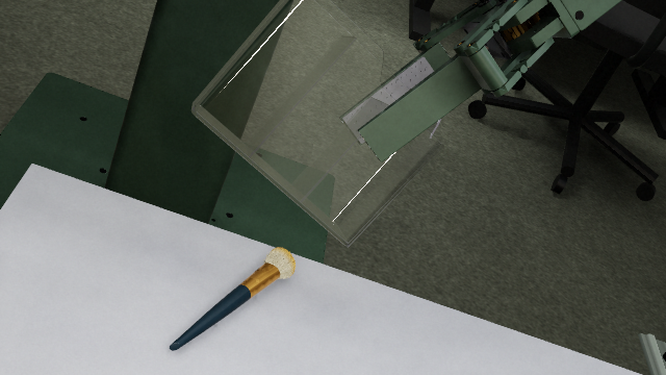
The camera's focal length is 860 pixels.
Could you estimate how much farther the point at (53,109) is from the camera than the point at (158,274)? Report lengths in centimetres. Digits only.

62.5

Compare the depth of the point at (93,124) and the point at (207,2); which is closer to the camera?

point at (207,2)

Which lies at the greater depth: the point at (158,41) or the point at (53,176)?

point at (158,41)

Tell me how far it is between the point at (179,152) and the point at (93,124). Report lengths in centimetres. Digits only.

40.9

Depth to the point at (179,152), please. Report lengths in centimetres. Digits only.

108.9

